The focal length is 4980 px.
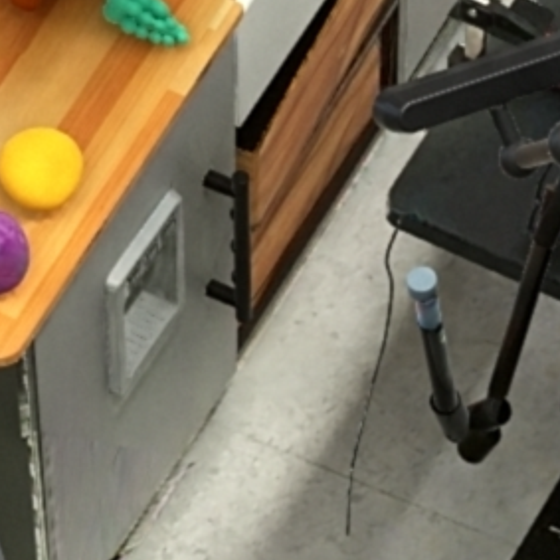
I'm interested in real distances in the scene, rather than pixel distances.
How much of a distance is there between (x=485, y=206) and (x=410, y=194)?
5.8 cm

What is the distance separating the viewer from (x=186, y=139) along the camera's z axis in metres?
4.053

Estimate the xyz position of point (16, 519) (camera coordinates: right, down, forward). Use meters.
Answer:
(-0.218, 0.198, 4.132)

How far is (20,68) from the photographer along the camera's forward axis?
3.999 metres

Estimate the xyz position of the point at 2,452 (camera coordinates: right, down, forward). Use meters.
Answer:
(-0.225, 0.140, 4.053)

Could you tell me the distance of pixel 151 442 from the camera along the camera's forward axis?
4309mm

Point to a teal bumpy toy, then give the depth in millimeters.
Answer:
(151,8), 3997 millimeters

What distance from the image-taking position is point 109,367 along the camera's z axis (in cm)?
410.7

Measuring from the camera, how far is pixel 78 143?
3.955m

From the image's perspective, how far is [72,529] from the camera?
13.801 feet

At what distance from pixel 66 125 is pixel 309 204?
0.601 meters

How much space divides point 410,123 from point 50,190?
54.6cm

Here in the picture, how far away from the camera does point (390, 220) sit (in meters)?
3.769

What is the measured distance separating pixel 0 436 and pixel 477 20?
541mm

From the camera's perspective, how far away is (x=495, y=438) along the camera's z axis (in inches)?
142.19

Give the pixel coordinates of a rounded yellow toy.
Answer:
(38,167)
